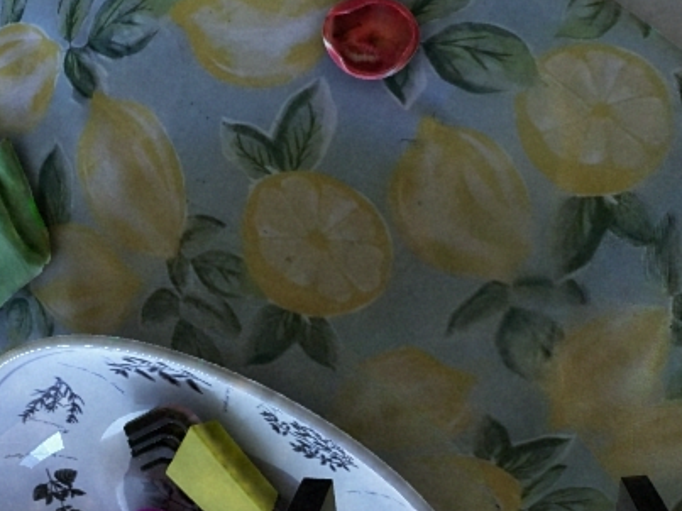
I want to know how far the spot at pixel (181, 53) is from the spot at pixel (342, 417). Use centimetres. No need to be exact.
Answer:
21
I want to know how far the spot at pixel (27, 349) is from the spot at pixel (192, 281). Use centimetres. No need to be exact.
Answer:
10
I want to know how far the spot at pixel (420, 383) is from the spot at pixel (660, 449). Use centimetres. No need to be exact.
Answer:
16
What's the camera depth reading for the spot at pixel (342, 417) (centimetres)? No need to be exact.
Answer:
31
Camera-wise, the spot at pixel (660, 449) or the spot at pixel (530, 156), which is closer?
Answer:
spot at pixel (530, 156)
Compute the depth of the spot at pixel (27, 349) in camera coordinates. Use centimetres. No need to be exact.
Answer:
24
